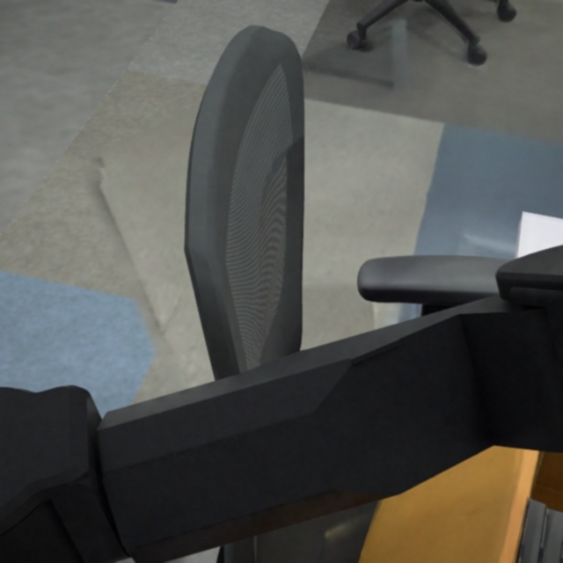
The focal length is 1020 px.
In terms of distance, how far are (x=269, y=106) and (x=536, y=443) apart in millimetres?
502

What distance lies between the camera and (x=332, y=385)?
22.40 inches

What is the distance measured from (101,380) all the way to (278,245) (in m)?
1.137

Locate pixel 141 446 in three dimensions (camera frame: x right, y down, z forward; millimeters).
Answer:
(-78, 91, 565)

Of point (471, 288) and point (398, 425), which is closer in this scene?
point (398, 425)

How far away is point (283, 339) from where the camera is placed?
3.990ft

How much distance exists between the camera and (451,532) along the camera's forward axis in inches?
32.95

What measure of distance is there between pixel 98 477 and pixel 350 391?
14.8 centimetres

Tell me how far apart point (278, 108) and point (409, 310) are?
1.354 metres

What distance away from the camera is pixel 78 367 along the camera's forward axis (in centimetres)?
212.6

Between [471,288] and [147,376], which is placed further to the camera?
[147,376]

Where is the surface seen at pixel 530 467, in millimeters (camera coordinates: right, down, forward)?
(199, 148, 816)

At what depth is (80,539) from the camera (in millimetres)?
567

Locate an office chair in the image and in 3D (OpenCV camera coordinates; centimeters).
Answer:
(252, 182), at (-2.6, -9.0, 93.1)

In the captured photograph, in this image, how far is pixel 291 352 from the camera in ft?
4.170

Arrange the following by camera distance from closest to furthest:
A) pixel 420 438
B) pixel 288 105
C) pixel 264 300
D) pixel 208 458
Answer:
pixel 208 458 → pixel 420 438 → pixel 264 300 → pixel 288 105

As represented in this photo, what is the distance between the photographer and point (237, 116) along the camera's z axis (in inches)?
35.34

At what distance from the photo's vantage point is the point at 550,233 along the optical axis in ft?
4.578
